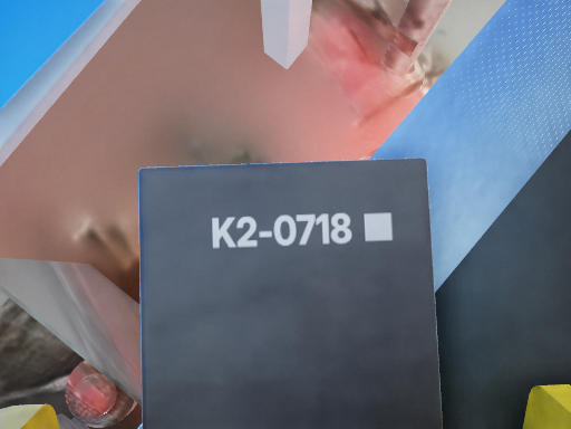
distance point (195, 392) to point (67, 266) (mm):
693
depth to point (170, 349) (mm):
98
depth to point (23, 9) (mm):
263
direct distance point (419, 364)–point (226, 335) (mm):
29
